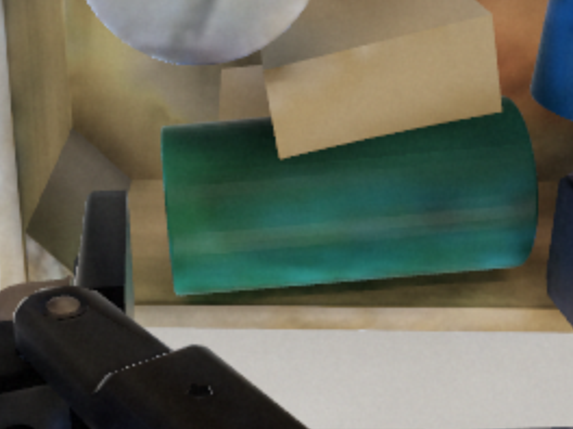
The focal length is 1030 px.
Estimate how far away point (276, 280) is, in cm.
17.4
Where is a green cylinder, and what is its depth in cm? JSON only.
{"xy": [474, 187], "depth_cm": 16.5}
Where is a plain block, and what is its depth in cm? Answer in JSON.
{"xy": [359, 68], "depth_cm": 16.5}
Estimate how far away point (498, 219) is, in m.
0.166
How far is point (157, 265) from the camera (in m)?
0.196
